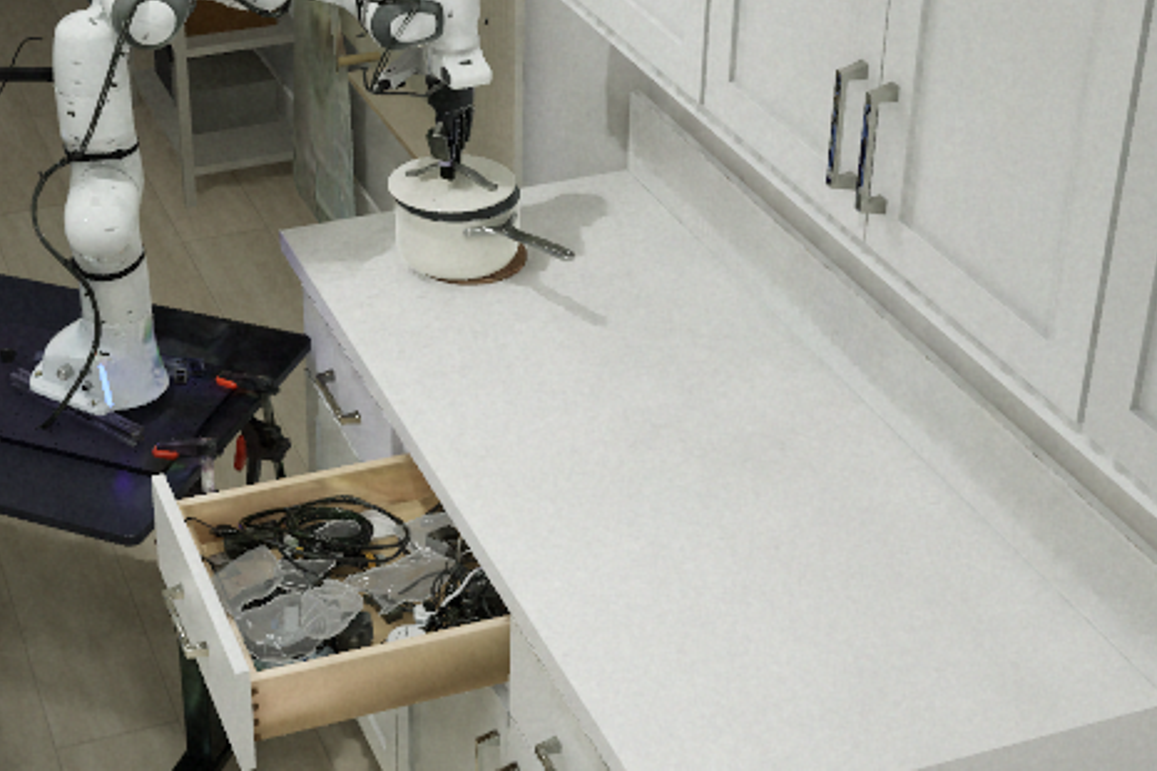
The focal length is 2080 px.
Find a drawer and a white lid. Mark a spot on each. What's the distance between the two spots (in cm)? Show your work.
Drawer: pixel (431, 660), depth ≈ 271.6 cm
White lid: pixel (493, 187), depth ≈ 325.2 cm
Offset across the image ≈ 64.1 cm
Depth offset = 325.2 - 271.6 = 53.6 cm
Straight-line distance = √(offset across the image² + depth offset²) = √(64.1² + 53.6²) = 83.6 cm
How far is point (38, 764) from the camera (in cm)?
373.6
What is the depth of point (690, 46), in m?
2.617
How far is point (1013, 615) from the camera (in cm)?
254.1
